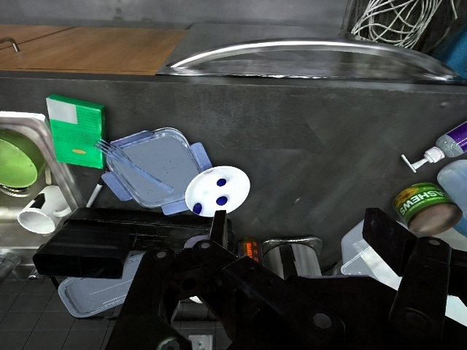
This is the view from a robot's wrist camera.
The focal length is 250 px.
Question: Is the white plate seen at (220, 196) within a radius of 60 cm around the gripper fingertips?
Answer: Yes

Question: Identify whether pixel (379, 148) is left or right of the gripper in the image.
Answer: Measured against the claw, pixel (379, 148) lies right.

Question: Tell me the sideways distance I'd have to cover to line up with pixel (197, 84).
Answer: The TCP must translate sideways to align with pixel (197, 84), by 10.3 cm to the left.

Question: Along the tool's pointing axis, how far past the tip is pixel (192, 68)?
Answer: Moving straight along its axis, the tool tip reaches the level of pixel (192, 68) after 35.4 cm.

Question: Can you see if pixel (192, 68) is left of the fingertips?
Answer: Yes

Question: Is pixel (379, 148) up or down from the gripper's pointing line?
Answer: In the gripper frame, pointing straight at pixel (379, 148) requires the gripper to move down.

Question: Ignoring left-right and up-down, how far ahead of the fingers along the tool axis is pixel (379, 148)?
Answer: Pixel (379, 148) lies ahead of the gripper tips, along the gripper axis, by 34.7 cm.

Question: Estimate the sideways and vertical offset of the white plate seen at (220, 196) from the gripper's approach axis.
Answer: In the tool frame, pointing the fingers straight at the white plate seen at (220, 196) calls for a shift of 7.4 cm to the left and 13.4 cm down.

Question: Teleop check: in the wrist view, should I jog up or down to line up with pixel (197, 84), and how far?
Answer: Measured in the wrist cam image, pixel (197, 84)'s vertical distance from the end effector's aim line is 9.5 cm up.

